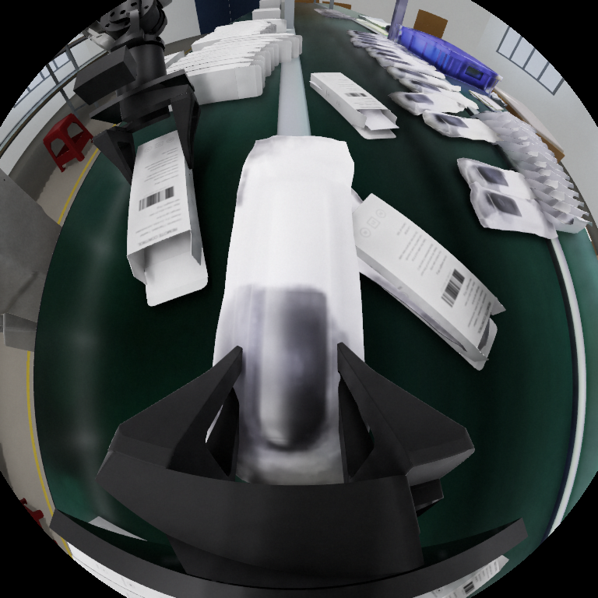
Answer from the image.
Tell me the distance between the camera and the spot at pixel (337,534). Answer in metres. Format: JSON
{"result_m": 0.027}
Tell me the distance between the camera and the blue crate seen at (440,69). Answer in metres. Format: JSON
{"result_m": 0.412}
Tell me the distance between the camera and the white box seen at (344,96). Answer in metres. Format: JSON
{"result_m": 0.261}
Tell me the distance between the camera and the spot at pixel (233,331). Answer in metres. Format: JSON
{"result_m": 0.110}
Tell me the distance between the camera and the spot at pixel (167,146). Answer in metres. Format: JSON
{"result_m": 0.191}
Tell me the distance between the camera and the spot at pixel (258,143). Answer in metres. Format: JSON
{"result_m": 0.151}
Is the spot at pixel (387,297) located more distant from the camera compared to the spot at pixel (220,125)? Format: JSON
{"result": false}
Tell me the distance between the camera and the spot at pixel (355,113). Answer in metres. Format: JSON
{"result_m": 0.254}
